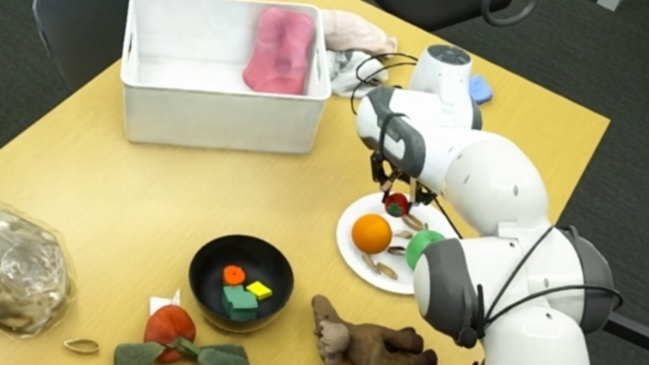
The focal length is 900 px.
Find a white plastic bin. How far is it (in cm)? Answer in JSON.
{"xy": [200, 41], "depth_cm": 187.2}
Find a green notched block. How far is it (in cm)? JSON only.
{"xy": [233, 300], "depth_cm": 144.1}
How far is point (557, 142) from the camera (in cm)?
188.9
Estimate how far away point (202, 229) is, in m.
1.588
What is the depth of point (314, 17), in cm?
184.4
